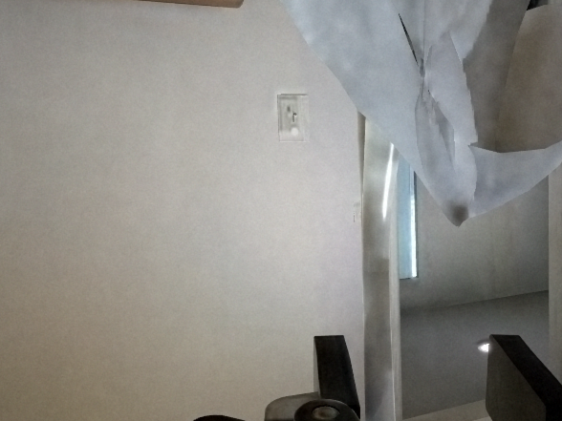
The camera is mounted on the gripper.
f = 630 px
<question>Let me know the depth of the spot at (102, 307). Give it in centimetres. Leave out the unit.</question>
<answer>188</answer>
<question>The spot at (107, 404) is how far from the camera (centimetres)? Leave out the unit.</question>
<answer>190</answer>
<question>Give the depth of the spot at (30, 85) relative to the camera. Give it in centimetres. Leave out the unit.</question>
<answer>177</answer>
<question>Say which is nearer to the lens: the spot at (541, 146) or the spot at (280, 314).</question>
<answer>spot at (541, 146)</answer>
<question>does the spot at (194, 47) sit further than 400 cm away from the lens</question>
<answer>no</answer>
